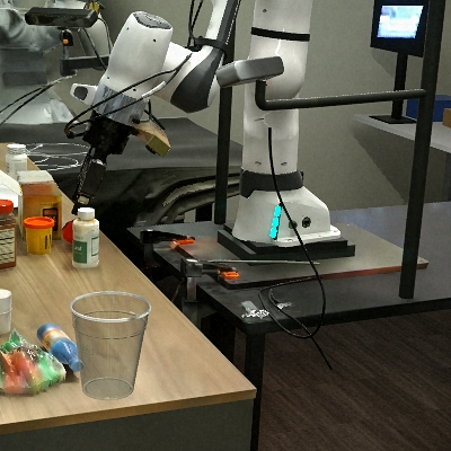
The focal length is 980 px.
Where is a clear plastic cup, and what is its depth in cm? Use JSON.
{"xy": [108, 372], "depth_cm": 110.8}
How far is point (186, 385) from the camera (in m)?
1.172
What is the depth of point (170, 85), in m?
1.653
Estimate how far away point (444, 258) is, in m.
2.060
